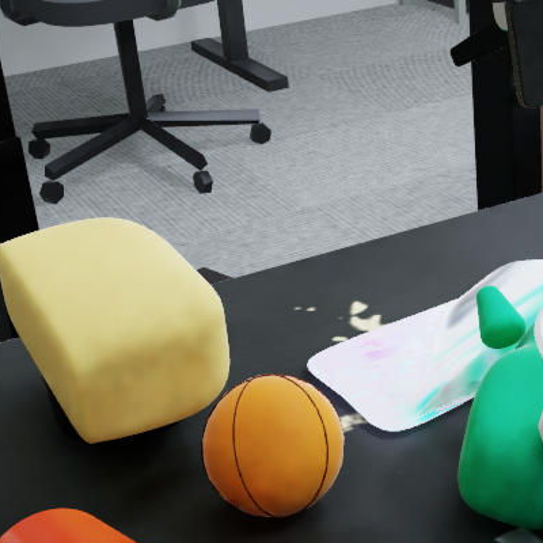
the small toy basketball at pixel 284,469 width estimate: 0.058 meters
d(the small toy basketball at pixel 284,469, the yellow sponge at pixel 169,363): 0.073 meters
